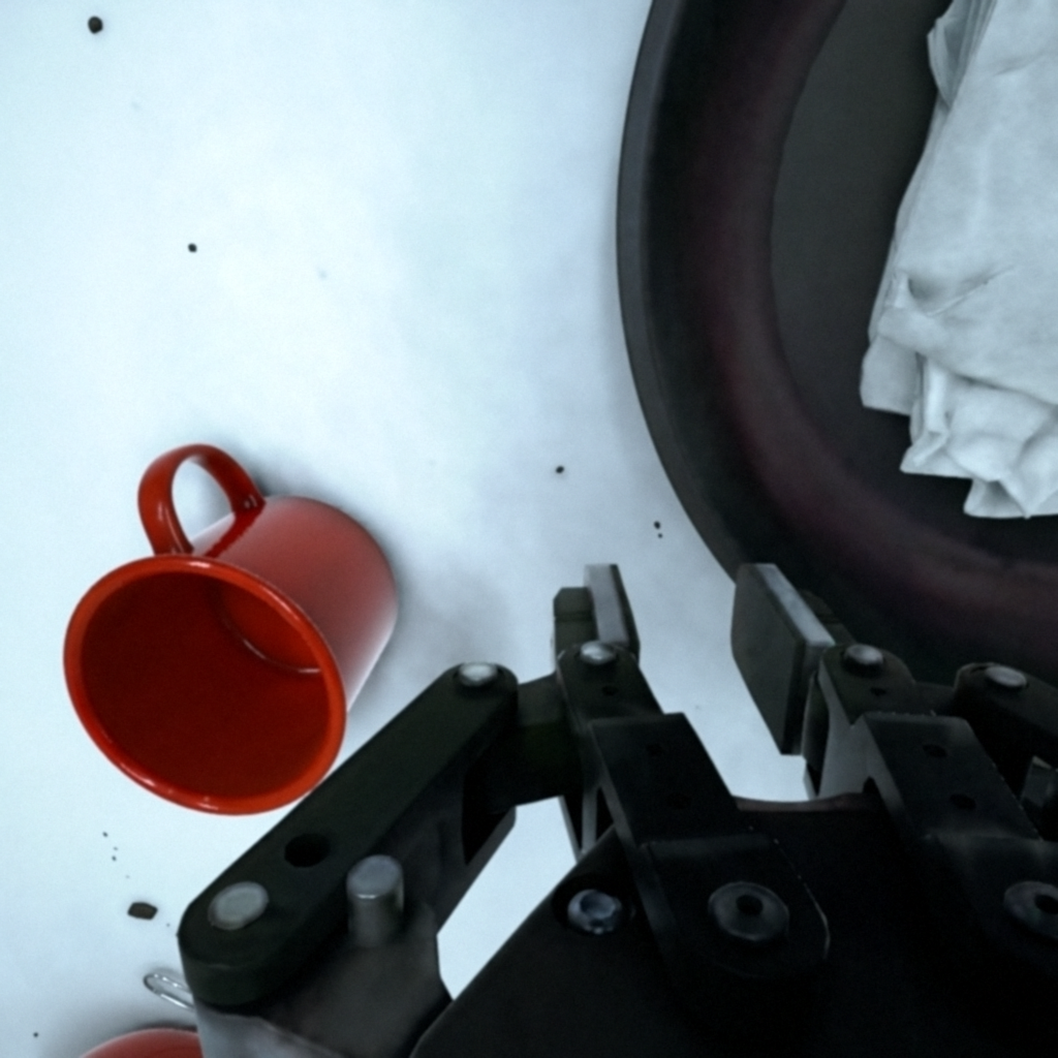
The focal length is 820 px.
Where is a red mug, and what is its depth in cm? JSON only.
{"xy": [203, 620], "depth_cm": 32.3}
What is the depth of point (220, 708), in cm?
30.6
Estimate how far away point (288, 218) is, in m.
0.279
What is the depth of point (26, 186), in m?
0.287
